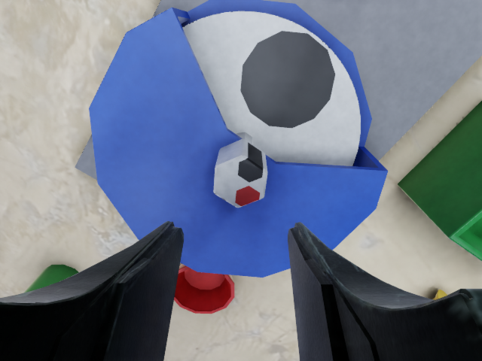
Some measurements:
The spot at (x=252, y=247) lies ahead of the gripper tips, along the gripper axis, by 2.5 cm.
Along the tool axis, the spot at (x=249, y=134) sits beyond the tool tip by 8.3 cm.
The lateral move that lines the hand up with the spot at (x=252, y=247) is 1.1 cm right.
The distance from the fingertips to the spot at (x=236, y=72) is 10.0 cm.
